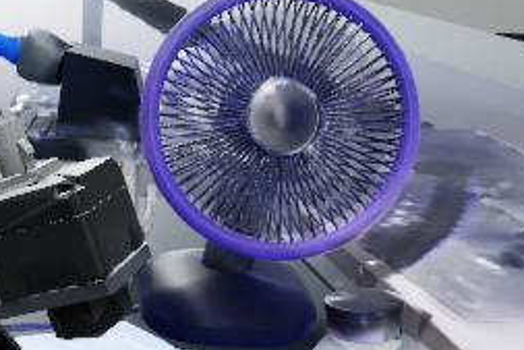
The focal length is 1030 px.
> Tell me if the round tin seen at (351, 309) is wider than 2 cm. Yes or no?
Yes.
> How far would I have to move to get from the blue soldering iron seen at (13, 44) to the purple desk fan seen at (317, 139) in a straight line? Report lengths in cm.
Approximately 21.1 cm.
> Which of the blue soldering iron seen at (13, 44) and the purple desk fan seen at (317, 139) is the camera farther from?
The blue soldering iron.
